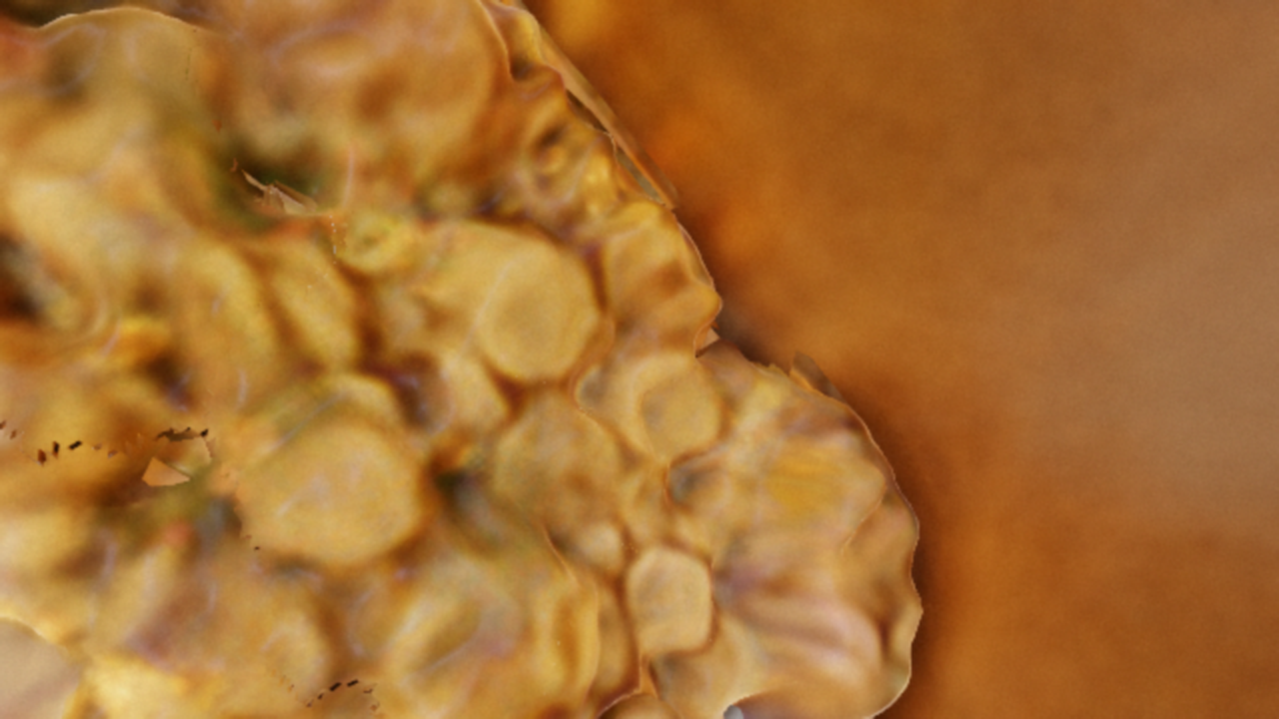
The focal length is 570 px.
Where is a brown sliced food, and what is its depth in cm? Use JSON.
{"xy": [366, 450], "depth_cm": 9.3}
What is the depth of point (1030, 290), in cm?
9.2
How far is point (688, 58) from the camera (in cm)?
10.9
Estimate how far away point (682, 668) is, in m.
0.134
